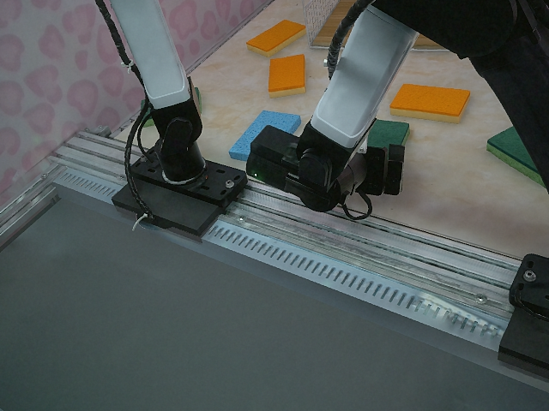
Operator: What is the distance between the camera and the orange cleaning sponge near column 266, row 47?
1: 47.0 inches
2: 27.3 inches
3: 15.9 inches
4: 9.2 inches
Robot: 1
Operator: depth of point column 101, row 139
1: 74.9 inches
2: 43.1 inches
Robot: 2
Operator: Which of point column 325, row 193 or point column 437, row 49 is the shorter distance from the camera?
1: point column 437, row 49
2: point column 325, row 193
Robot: 2
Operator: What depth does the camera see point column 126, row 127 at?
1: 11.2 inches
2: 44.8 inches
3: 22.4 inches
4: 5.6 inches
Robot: 2
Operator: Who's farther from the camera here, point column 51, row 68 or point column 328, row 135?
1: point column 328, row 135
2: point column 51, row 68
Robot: 2
